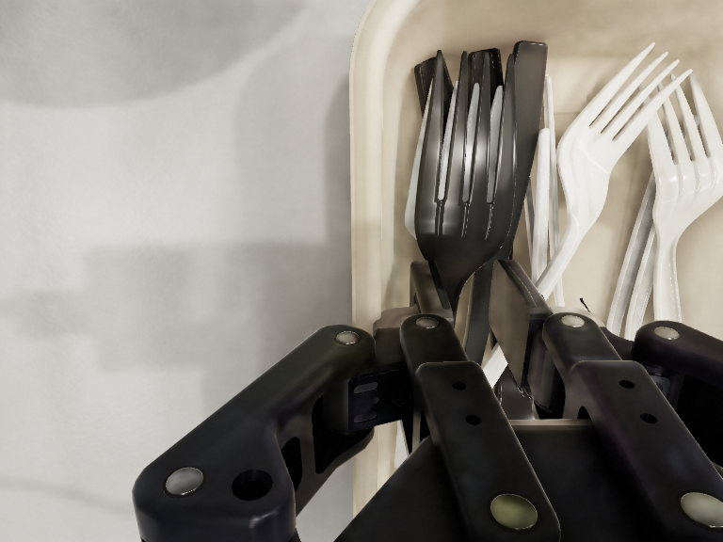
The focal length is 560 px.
Operator: Estimate the distance between the camera and the spot at (658, 88). I need it in inches. Digits only.
Robot: 7
Operator: Which sits closer to the camera, the spot at (141, 475) or the white plastic fork at (677, 211), in this frame?
Robot: spot at (141, 475)
Operator: What's the camera depth reading for the spot at (542, 55)? I need it in inches. Digits only.
Robot: 6
Operator: Checking: how far is the black plastic fork at (447, 222) from my camera right now? I need it in inches. Digits only.
Robot: 6
Operator: For this image, determine the depth of the spot at (364, 433). I need it in inches. Digits only.
Robot: 5
Operator: Does the spot at (482, 214) lie beyond 8 inches of the camera?
Robot: No.
Operator: Tell me if the spot at (662, 485) is nearer to the camera than 1.7 inches.
Robot: No.
